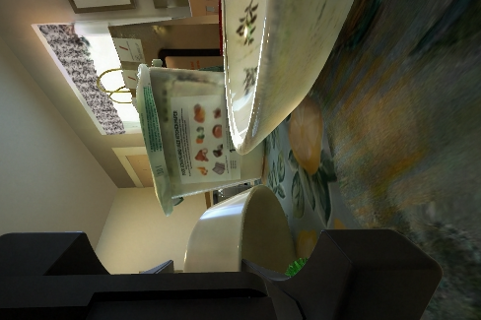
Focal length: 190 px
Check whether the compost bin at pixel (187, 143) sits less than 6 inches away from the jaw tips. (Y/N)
N

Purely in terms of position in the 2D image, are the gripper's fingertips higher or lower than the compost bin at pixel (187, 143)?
lower

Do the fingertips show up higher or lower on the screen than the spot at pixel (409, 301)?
higher

